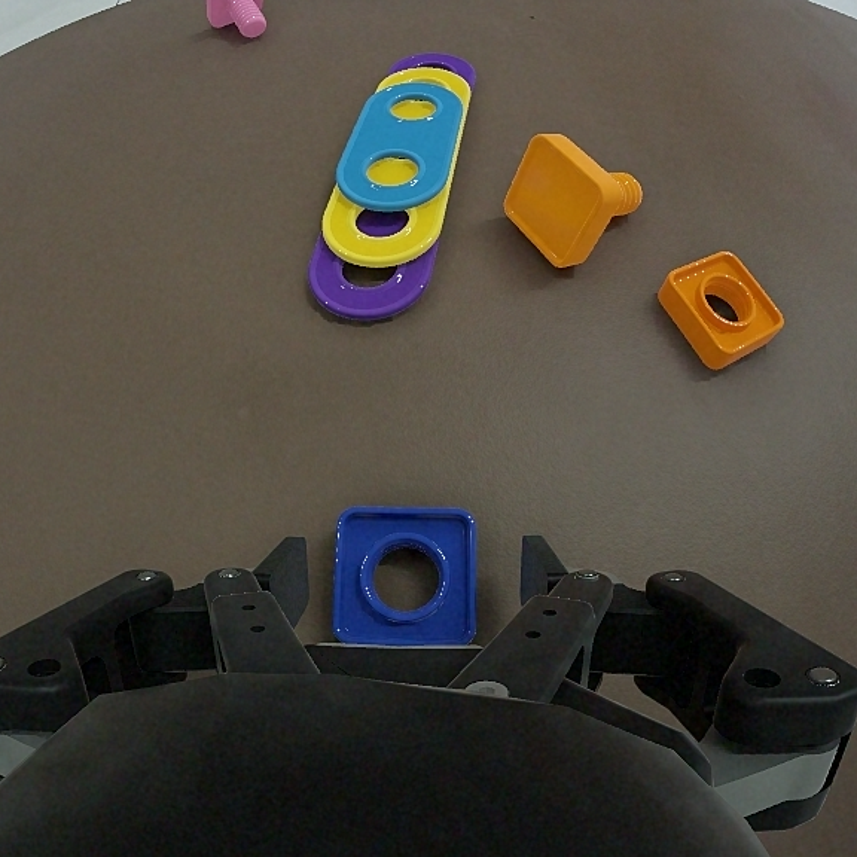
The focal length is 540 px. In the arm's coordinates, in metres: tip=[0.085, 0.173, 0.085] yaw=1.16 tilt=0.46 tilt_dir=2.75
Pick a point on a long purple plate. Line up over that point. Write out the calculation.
Long purple plate: at (357, 299)
Spot straight below the gripper: (415, 568)
Error right in the image ≈ -0.025 m
Error up in the image ≈ 0.103 m
Image right, in the arm's axes = (cos(yaw), sin(yaw)) = (cos(1.16), sin(1.16)) = (0.399, 0.917)
Image up, in the arm's axes = (-sin(yaw), cos(yaw)) = (-0.917, 0.399)
Move = error right · image right + error up · image up = -0.025 · (0.399, 0.917) + 0.103 · (-0.917, 0.399) = (-0.104, 0.018) m
Goal = tip + move = (0.085, 0.173) + (-0.104, 0.018) = (-0.019, 0.191) m
Length of the move = √((-0.104)² + 0.018²) = 0.106 m
Already lined up (within 0.02 m)? 0.106 ≥ 0.02, so no
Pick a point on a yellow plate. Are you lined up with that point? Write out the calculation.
Yellow plate: at (341, 232)
Spot straight below the gripper: (415, 568)
Error right in the image ≈ -0.034 m
Error up in the image ≈ 0.136 m
Image right, in the arm's axes = (cos(yaw), sin(yaw)) = (cos(1.16), sin(1.16)) = (0.399, 0.917)
Image up, in the arm's axes = (-sin(yaw), cos(yaw)) = (-0.917, 0.399)
Move = error right · image right + error up · image up = -0.034 · (0.399, 0.917) + 0.136 · (-0.917, 0.399) = (-0.138, 0.023) m
Goal = tip + move = (0.085, 0.173) + (-0.138, 0.023) = (-0.053, 0.196) m
Length of the move = √((-0.138)² + 0.023²) = 0.140 m
Lined up (within 0.02 m)? 0.140 ≥ 0.02, so no
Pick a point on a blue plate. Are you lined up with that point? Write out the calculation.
Blue plate: at (351, 176)
Spot straight below the gripper: (415, 568)
Error right in the image ≈ -0.031 m
Error up in the image ≈ 0.167 m
Image right, in the arm's axes = (cos(yaw), sin(yaw)) = (cos(1.16), sin(1.16)) = (0.399, 0.917)
Image up, in the arm's axes = (-sin(yaw), cos(yaw)) = (-0.917, 0.399)
Move = error right · image right + error up · image up = -0.031 · (0.399, 0.917) + 0.167 · (-0.917, 0.399) = (-0.166, 0.038) m
Goal = tip + move = (0.085, 0.173) + (-0.166, 0.038) = (-0.081, 0.211) m
Length of the move = √((-0.166)² + 0.038²) = 0.170 m
Lined up (within 0.02 m)? 0.170 ≥ 0.02, so no
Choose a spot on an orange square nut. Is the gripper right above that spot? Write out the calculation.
Orange square nut: at (713, 273)
Spot straight below the gripper: (415, 568)
Error right in the image ≈ 0.127 m
Error up in the image ≈ 0.119 m
Image right, in the arm's axes = (cos(yaw), sin(yaw)) = (cos(1.16), sin(1.16)) = (0.399, 0.917)
Image up, in the arm's axes = (-sin(yaw), cos(yaw)) = (-0.917, 0.399)
Move = error right · image right + error up · image up = 0.127 · (0.399, 0.917) + 0.119 · (-0.917, 0.399) = (-0.058, 0.164) m
Goal = tip + move = (0.085, 0.173) + (-0.058, 0.164) = (0.027, 0.337) m
Length of the move = √((-0.058)² + 0.164²) = 0.174 m
Lined up (within 0.02 m)? 0.174 ≥ 0.02, so no
